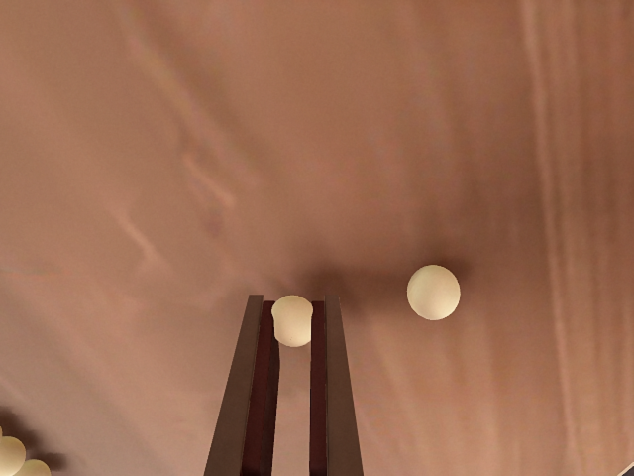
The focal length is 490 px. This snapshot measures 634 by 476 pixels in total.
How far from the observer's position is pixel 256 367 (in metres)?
0.10

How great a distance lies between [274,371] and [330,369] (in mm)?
20

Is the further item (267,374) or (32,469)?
(32,469)

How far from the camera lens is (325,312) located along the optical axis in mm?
110

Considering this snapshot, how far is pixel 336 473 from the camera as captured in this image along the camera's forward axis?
0.261ft

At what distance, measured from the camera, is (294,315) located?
10.8cm

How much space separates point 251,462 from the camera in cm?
8.2

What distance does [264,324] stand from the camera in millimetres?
108

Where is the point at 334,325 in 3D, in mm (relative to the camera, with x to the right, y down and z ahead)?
(4, 19, 107)

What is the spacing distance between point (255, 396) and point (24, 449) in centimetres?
12.4

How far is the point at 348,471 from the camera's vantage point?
0.08 metres

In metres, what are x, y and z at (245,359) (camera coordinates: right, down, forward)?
(-0.015, 0.025, 0.099)

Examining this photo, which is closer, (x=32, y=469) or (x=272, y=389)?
(x=272, y=389)

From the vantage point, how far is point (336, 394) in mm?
92

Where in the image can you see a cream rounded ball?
[293,323]

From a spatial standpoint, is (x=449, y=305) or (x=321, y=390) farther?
(x=449, y=305)

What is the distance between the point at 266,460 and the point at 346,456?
2.0cm

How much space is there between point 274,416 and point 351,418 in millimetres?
30
